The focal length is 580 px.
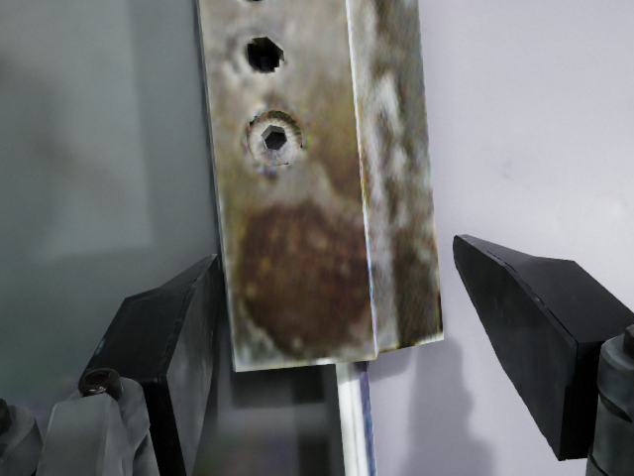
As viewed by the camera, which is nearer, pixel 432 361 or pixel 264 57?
pixel 264 57

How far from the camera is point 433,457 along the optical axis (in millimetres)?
158

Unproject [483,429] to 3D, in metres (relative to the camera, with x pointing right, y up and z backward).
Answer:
(0.045, -0.052, -0.158)

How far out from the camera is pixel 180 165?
0.15m

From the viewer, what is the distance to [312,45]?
11.3cm

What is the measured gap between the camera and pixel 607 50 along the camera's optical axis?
153mm

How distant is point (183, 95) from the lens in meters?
0.15

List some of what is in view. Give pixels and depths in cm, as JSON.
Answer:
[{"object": "rusty perforated metal bar", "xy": [296, 184], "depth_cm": 11.5}]

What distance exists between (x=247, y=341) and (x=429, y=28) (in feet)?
0.30

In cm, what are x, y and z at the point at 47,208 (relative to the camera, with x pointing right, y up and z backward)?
(-7.1, 0.8, -15.2)

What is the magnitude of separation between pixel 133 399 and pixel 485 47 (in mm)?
124

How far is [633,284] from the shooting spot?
15.7cm

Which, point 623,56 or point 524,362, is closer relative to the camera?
point 524,362

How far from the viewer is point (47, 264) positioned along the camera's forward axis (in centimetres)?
15.3

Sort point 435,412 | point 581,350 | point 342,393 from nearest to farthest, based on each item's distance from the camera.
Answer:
point 581,350, point 342,393, point 435,412

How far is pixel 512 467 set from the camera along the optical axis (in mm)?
159

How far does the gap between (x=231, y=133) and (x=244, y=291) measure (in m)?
0.03

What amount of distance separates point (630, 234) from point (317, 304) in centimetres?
9.3
